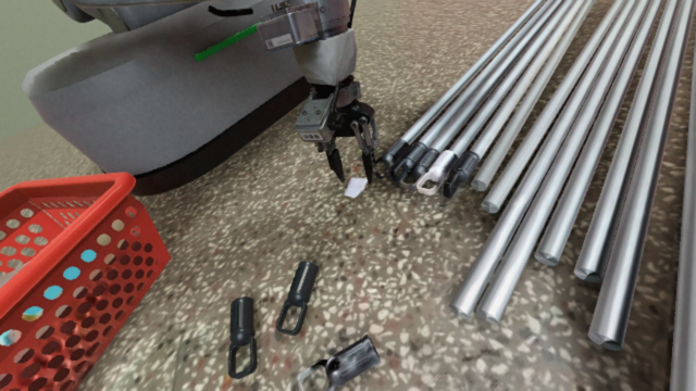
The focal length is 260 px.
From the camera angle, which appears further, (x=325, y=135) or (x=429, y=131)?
(x=429, y=131)

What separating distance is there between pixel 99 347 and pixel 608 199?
0.664m

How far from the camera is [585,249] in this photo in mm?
264

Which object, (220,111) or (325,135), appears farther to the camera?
(220,111)

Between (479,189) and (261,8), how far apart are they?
488mm

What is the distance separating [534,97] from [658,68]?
18.3 cm

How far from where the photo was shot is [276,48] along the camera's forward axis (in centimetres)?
24.0

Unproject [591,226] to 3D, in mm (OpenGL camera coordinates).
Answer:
(264, -34, -281)

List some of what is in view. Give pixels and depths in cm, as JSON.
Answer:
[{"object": "red plastic basket", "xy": [23, 284], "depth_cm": 24.6}, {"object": "capped gray pole", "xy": [421, 168], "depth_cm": 39.5}, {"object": "uncapped gray pole", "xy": [604, 225], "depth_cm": 27.2}]

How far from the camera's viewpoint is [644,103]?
1.223ft

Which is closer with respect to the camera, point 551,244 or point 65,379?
point 551,244

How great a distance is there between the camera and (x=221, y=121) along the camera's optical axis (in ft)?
1.535

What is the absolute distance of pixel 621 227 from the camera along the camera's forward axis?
0.271 metres

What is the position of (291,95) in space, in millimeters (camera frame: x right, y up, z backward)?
(-121, 218, -560)

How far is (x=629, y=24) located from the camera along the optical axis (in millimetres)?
533

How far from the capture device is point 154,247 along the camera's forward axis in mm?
402

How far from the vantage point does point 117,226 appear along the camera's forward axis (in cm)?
38.5

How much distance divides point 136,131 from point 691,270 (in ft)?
2.198
